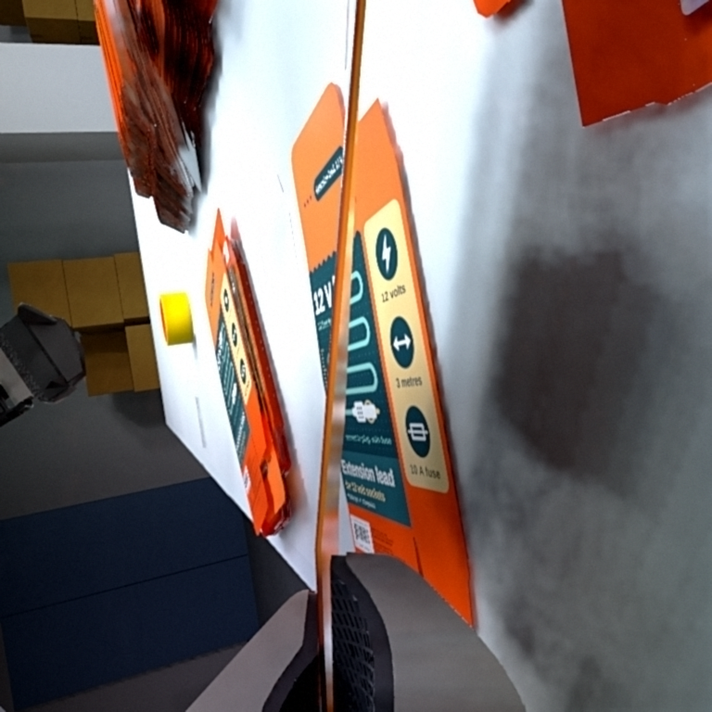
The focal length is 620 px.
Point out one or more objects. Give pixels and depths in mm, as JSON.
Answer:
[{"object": "flat orange box", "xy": [225, 312], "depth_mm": 614}]

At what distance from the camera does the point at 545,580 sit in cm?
20.7

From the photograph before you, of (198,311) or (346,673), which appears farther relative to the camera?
(198,311)

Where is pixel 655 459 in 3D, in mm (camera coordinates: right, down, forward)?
(76, 26, 156)

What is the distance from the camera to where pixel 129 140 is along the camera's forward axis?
2.530 ft

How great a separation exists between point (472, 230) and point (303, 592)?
0.147 m

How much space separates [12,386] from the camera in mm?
394

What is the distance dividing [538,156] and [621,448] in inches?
3.41

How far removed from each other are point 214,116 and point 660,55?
0.572 metres

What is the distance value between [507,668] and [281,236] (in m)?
0.325

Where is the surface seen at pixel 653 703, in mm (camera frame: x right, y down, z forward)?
(81, 95, 169)

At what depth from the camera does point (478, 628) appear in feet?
0.842

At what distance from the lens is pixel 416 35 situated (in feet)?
0.771

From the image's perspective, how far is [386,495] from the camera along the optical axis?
1.068 ft

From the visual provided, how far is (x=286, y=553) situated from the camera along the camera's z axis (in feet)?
2.011

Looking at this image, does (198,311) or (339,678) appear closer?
(339,678)

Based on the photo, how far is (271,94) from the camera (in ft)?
1.411

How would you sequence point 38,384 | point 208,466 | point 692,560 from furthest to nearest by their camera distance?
point 208,466 → point 38,384 → point 692,560
